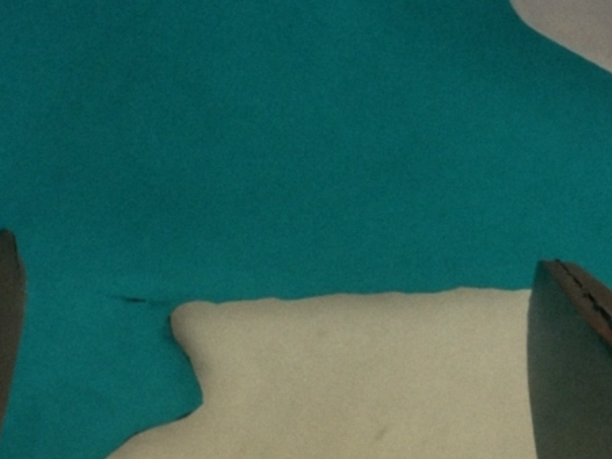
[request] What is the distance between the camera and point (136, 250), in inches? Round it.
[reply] About 15 in
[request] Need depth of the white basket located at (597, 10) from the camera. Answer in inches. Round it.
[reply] About 11 in
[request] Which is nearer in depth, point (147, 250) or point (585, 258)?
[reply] Point (147, 250)
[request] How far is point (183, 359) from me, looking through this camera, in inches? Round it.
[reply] About 16 in
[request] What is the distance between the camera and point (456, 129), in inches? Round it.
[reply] About 17 in
